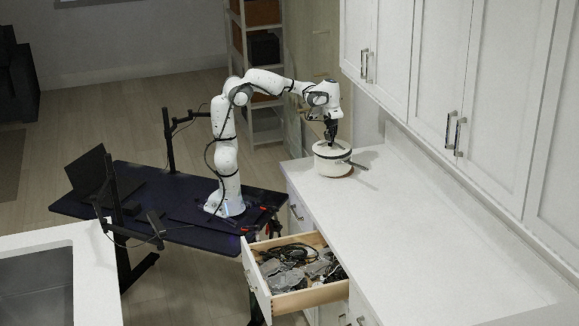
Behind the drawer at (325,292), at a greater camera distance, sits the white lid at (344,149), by 0.5 m.
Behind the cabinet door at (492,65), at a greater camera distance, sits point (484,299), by 0.5 m.
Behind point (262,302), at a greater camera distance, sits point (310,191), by 0.5 m.
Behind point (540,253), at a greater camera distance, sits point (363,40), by 0.5 m.
